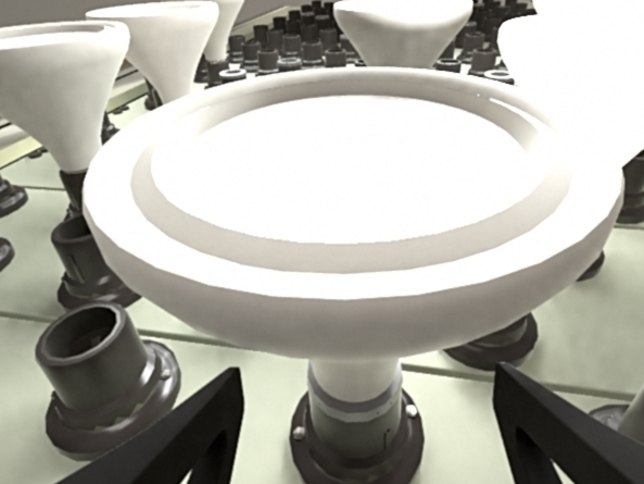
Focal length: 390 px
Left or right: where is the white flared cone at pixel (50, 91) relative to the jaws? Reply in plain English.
Relative to my fingers, the white flared cone at pixel (50, 91) is on my left.
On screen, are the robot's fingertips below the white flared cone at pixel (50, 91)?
Yes.
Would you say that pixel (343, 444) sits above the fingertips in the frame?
No.
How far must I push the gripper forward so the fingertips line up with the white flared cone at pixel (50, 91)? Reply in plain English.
The forward distance from the fingertips along the gripper's pointing direction to the white flared cone at pixel (50, 91) is 16 cm.
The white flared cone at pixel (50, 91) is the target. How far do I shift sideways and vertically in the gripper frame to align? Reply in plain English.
The in-plane displacement from the gripper axis to the white flared cone at pixel (50, 91) amounts to 19 cm to the left and 7 cm up.
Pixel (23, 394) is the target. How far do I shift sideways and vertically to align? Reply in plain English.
Aiming the tool tip at pixel (23, 394) without moving forward requires 17 cm to the left and 8 cm down.
